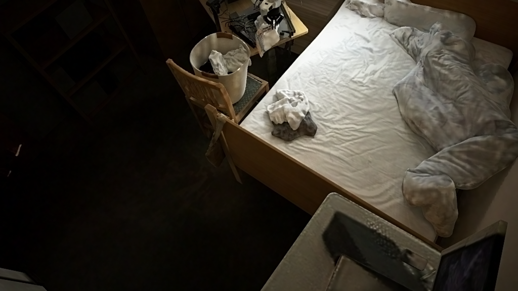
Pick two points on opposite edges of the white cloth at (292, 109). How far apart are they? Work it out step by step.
True span ≈ 23.3 cm
Opposite edges: (277, 101), (304, 116)
Span in pixels = √((304 - 277)² + (116 - 101)²) = 31 px
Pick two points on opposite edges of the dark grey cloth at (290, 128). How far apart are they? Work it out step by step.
True span ≈ 31.2 cm
Opposite edges: (271, 133), (314, 122)
Span in pixels = √((314 - 271)² + (133 - 122)²) = 44 px
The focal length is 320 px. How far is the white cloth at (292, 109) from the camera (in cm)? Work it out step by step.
Depth = focal length × true span / span in pixels = 320 × 23.3 / 31 = 240.5 cm
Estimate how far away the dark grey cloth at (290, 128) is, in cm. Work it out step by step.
Depth = focal length × true span / span in pixels = 320 × 31.2 / 44 = 226.9 cm
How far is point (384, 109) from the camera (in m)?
2.326
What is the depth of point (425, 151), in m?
2.128
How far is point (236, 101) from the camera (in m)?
2.470
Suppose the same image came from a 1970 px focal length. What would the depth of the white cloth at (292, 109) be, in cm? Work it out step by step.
Depth = focal length × true span / span in pixels = 1970 × 23.3 / 31 = 1480.7 cm
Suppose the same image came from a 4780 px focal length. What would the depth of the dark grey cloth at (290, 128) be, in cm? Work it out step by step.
Depth = focal length × true span / span in pixels = 4780 × 31.2 / 44 = 3389.5 cm
